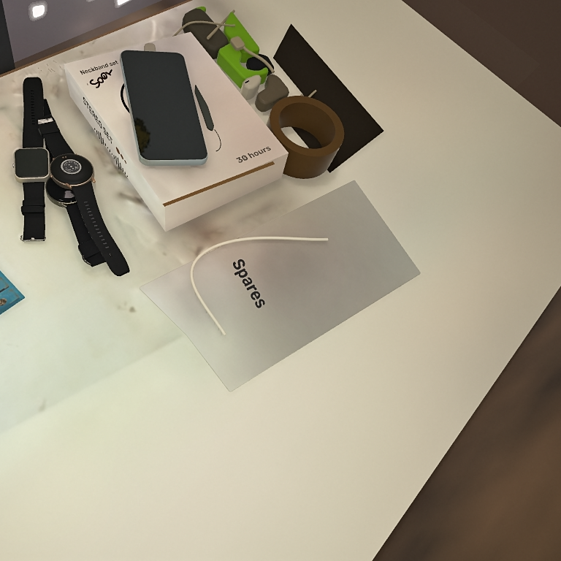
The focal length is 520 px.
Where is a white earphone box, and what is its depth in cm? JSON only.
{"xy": [91, 84], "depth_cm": 59.6}
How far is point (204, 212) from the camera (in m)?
0.616
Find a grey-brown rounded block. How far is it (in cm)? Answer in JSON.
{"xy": [273, 88], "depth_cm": 71.9}
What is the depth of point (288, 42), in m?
0.799
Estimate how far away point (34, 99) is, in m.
0.631
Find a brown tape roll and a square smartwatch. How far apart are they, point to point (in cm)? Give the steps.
Brown tape roll: pixel (323, 128), depth: about 70.0 cm
Square smartwatch: pixel (33, 209), depth: about 56.4 cm
Gap across the image: about 35.6 cm
Depth gap = 70.0 - 56.4 = 13.6 cm
Straight-line distance = sqrt(gap across the image^2 + depth gap^2) = sqrt(35.6^2 + 13.6^2) = 38.1 cm
